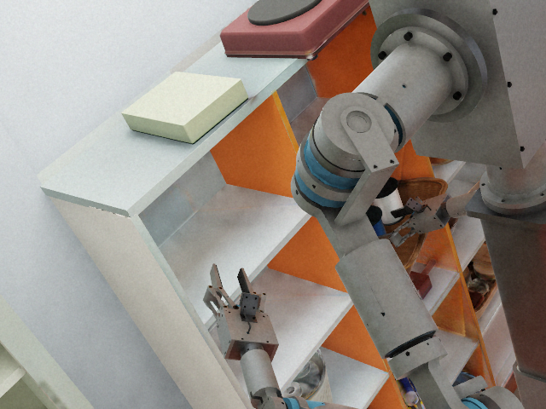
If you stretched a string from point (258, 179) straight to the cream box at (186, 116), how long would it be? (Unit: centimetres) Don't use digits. Thirty-nine centimetres.
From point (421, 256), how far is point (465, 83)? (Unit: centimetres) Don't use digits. One hundred thirty-two centimetres.
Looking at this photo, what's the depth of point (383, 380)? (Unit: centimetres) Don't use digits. One hundred ninety-one centimetres.
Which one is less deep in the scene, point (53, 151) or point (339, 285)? Point (53, 151).
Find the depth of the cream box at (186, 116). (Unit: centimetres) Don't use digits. One hundred thirty-four centimetres.
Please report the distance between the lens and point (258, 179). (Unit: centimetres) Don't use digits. One hundred sixty-nine centimetres.
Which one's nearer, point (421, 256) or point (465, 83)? Point (465, 83).
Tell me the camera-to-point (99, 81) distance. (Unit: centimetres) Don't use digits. One hundred fifty-two centimetres.
